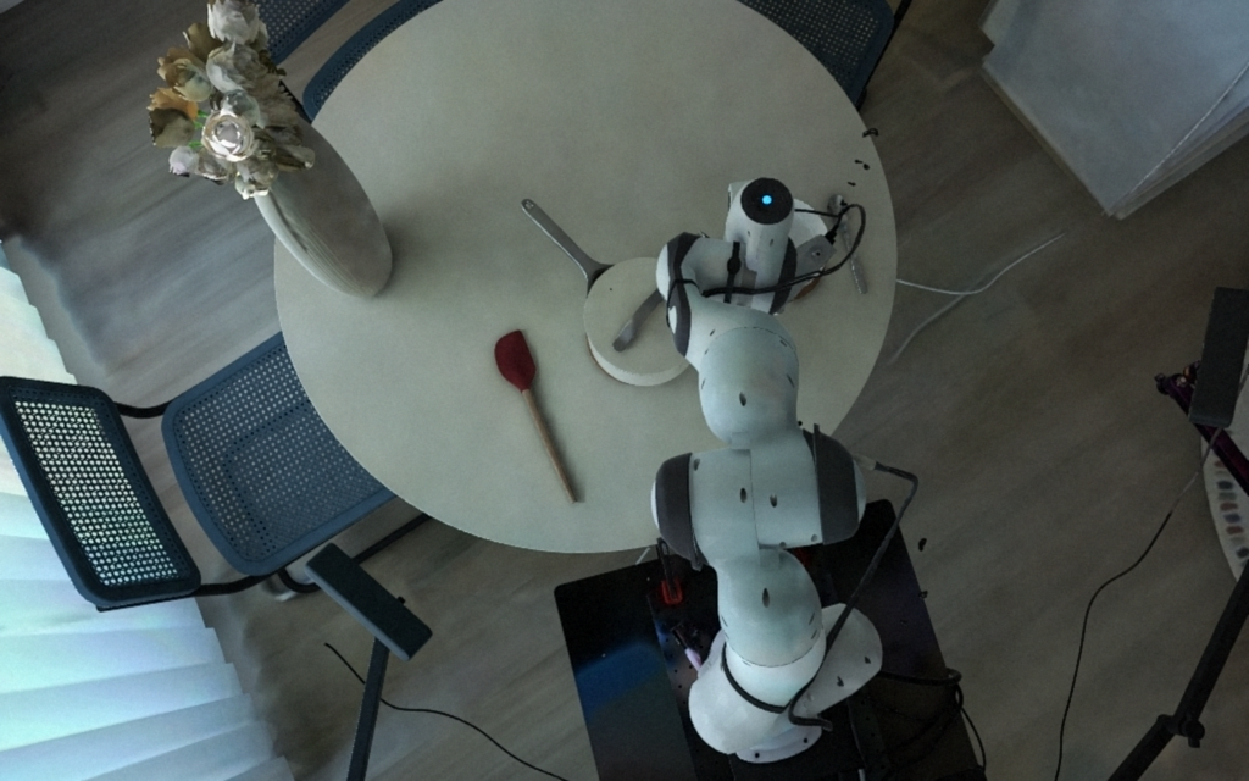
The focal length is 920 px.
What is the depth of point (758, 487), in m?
0.91
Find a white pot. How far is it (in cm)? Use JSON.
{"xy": [589, 267], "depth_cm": 154.5}
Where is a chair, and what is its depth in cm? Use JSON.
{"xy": [182, 563], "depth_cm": 169.2}
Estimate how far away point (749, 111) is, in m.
1.73
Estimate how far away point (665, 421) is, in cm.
160.0
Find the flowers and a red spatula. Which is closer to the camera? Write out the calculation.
Flowers: at (246, 104), depth ≈ 106.1 cm
Red spatula: at (516, 353), depth ≈ 161.9 cm
Comparison: 106.1 < 161.9
Answer: flowers
